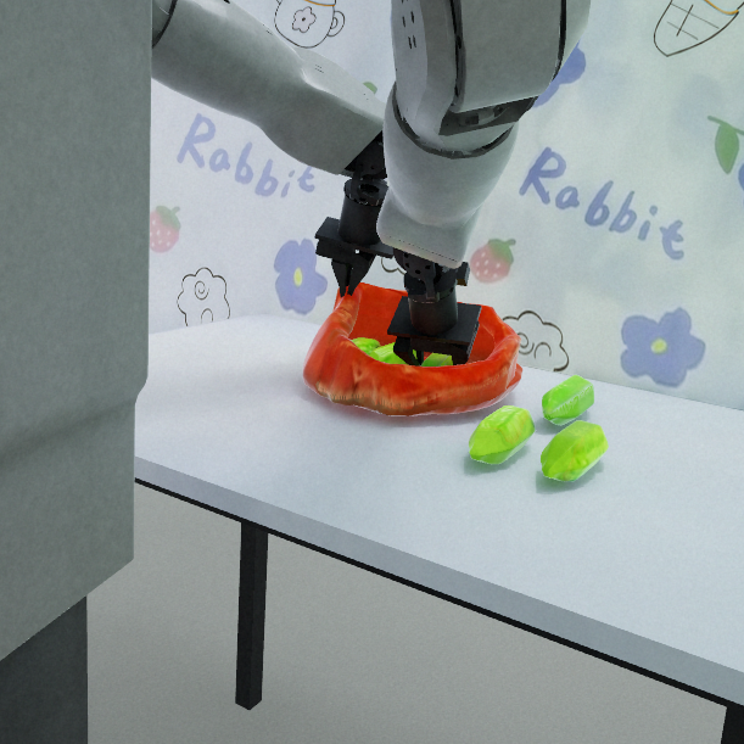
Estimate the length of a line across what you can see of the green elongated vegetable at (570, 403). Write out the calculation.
True span ≈ 4.3 cm
Opposite edges: (557, 384), (578, 416)
Apparent span = √((578 - 557)² + (416 - 384)²) = 38 px
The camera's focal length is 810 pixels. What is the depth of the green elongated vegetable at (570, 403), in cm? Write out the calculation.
Depth = focal length · true span / apparent span = 810 · 4.3 / 38 = 91.7 cm
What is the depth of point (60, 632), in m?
0.504
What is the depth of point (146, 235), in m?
0.486
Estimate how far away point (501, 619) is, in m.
0.658
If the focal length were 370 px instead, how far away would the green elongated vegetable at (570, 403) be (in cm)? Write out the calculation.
Depth = focal length · true span / apparent span = 370 · 4.3 / 38 = 41.9 cm
